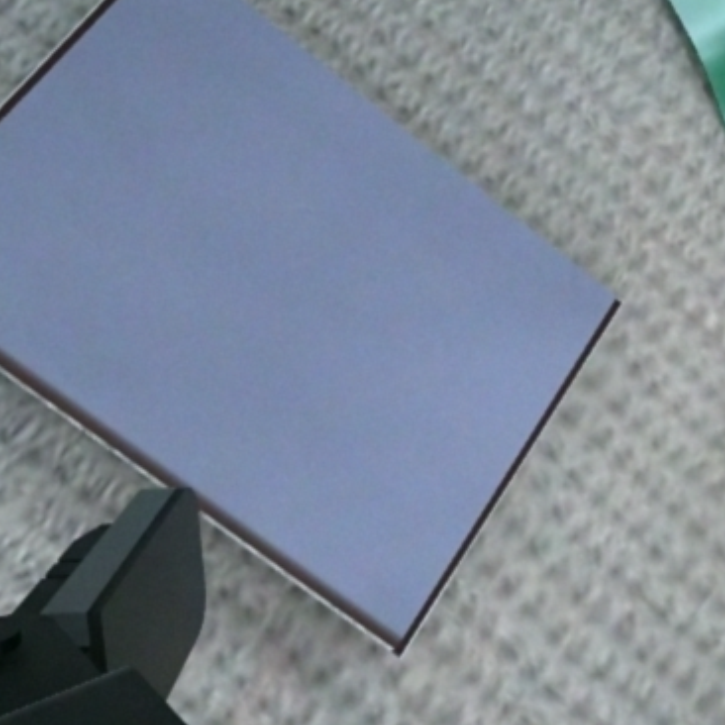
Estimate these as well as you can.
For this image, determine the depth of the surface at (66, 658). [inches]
4 inches
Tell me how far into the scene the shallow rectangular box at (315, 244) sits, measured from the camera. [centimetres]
22 centimetres
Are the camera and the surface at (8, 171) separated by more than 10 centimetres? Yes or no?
Yes
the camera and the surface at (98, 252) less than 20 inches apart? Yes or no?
Yes
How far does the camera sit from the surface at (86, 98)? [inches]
8 inches
